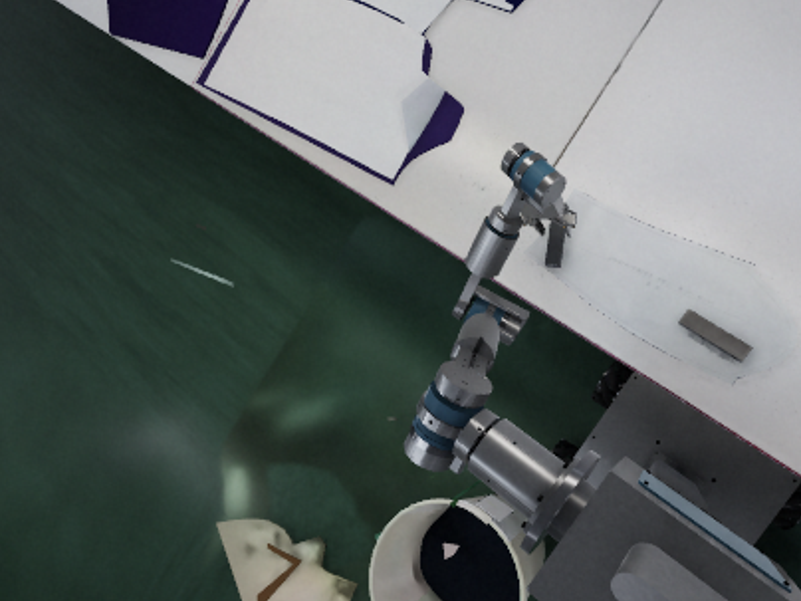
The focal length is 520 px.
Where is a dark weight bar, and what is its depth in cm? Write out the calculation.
Pixel: (698, 322)
Opposite edges: (682, 315), (747, 355)
Apparent size = sqrt((747 - 682)^2 + (355 - 315)^2) = 76 px
Actual size: about 15.2 cm
Depth = focal length * actual size / apparent size = 520 * 15.2 / 76 = 104.0 cm
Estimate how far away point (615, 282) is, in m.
1.207
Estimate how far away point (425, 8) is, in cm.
146.4
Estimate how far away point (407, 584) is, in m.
1.811
